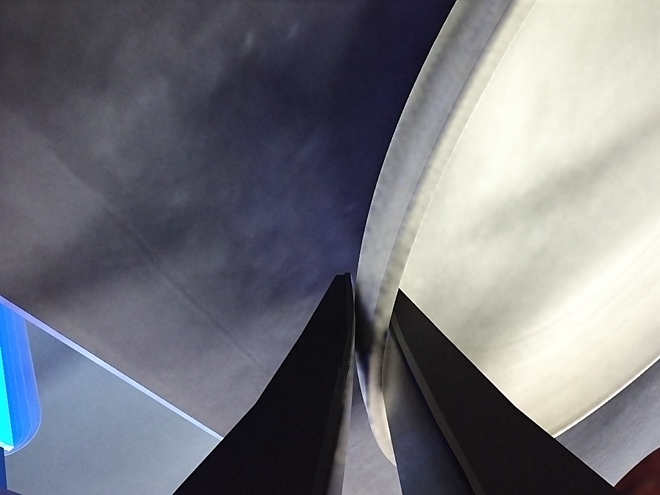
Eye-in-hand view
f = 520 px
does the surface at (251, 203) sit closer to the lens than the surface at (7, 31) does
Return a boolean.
false
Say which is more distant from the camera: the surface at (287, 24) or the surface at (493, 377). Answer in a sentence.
For the surface at (287, 24) versus the surface at (493, 377), the deeper object is the surface at (493, 377).
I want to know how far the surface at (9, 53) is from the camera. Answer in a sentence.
From the viewpoint of this photo, the surface at (9, 53) is 72 millimeters away.
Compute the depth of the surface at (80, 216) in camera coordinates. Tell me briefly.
The scene depth at the surface at (80, 216) is 91 millimeters.
